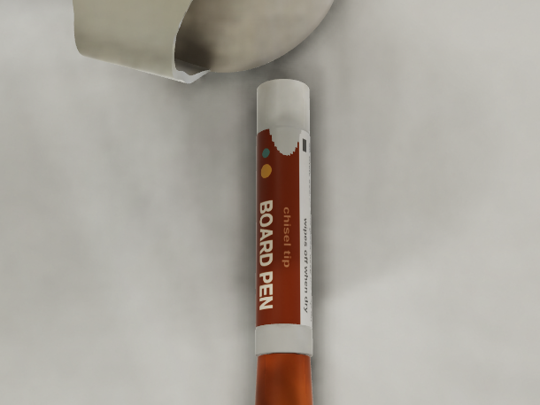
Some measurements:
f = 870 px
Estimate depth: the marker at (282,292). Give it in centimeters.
26.2 centimeters
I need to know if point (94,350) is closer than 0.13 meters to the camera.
nope
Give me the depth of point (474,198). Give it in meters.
0.286 meters
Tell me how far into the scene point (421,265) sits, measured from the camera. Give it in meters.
0.279 meters
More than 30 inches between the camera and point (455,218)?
nope
